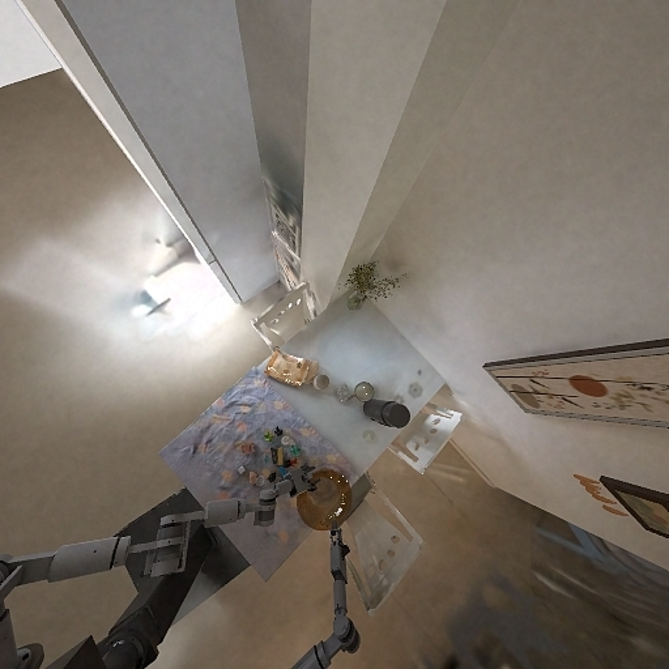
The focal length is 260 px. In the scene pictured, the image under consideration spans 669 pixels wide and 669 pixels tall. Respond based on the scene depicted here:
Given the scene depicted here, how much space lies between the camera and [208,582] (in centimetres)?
143.5

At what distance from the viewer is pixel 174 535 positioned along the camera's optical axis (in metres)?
0.77

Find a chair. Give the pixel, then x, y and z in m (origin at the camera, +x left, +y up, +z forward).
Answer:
(370,536), at (-0.193, -1.085, 1.385)

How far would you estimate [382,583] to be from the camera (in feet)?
3.81

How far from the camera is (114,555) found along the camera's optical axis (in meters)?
0.70

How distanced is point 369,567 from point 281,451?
704 mm

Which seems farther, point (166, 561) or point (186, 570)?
point (186, 570)

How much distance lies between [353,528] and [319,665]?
681mm

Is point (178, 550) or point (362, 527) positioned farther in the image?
point (362, 527)

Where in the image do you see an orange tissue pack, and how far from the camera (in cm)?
(289,373), 135.8 cm

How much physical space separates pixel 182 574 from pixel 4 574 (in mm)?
746

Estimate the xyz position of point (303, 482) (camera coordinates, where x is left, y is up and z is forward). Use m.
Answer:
(0.133, -0.643, 1.119)

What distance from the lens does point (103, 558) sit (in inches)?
26.81

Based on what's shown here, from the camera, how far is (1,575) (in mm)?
590

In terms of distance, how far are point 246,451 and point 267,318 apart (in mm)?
675

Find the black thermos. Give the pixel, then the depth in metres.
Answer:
[370, 408], 1.291 metres

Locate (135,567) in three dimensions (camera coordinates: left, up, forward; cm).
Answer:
(108.2, -126.7, 140.1)

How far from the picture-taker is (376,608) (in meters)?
1.09

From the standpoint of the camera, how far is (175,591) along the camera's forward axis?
3.493 ft

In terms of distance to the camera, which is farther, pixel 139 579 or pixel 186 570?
pixel 139 579
